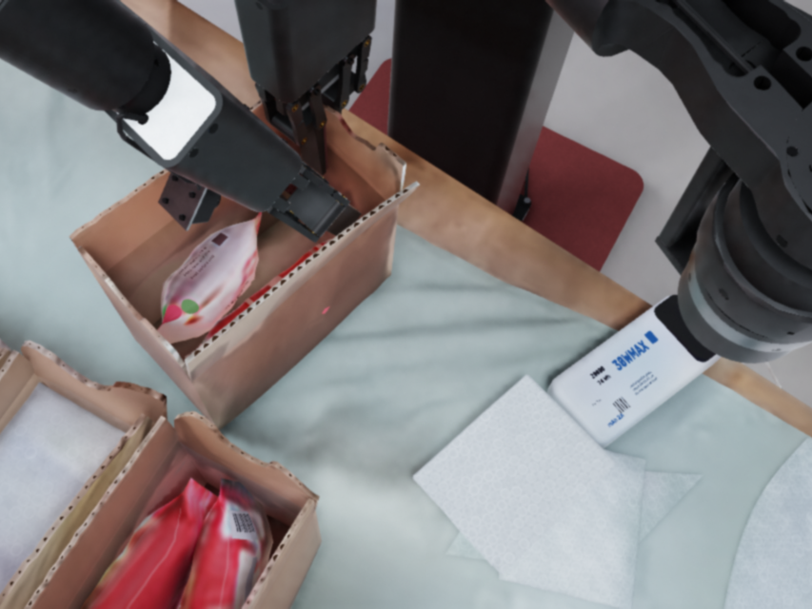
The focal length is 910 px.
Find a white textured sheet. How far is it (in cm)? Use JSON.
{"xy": [537, 443], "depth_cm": 72.9}
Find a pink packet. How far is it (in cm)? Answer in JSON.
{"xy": [205, 290], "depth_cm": 68.6}
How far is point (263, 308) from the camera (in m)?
0.611
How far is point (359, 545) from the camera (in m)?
0.726
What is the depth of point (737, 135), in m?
0.326
